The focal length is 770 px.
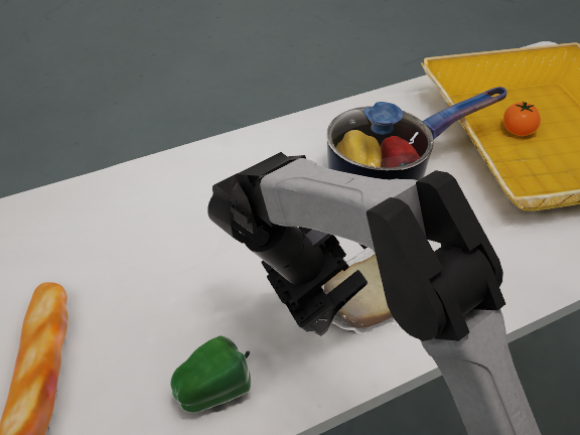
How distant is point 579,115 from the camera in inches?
56.24

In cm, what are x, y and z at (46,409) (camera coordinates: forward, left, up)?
(91.7, 28.7, -22.7)

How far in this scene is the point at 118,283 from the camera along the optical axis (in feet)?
3.623

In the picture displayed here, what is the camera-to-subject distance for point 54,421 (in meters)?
0.934

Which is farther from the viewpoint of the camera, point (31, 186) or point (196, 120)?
point (196, 120)

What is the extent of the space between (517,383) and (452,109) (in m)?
0.682

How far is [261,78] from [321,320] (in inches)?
80.87

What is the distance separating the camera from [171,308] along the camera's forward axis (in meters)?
1.071

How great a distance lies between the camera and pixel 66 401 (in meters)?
0.956

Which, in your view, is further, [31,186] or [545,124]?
[31,186]

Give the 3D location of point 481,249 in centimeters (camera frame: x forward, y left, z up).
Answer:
(68.1, -17.2, -2.8)

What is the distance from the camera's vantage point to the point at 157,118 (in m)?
2.715

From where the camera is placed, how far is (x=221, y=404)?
95.5 cm

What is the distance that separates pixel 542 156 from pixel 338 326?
20.98 inches

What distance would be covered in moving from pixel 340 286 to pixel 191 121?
185.0cm

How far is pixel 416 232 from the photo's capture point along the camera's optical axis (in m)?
0.650

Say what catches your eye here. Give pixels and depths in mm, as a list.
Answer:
- clear glass pot lid (378, 130): 1205 mm
- green bell pepper (225, 382): 911 mm
- orange brown baguette (48, 304): 1030 mm
- tomato (525, 116): 1338 mm
- dark blue pot (465, 108): 1283 mm

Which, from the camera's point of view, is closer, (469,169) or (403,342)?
(403,342)
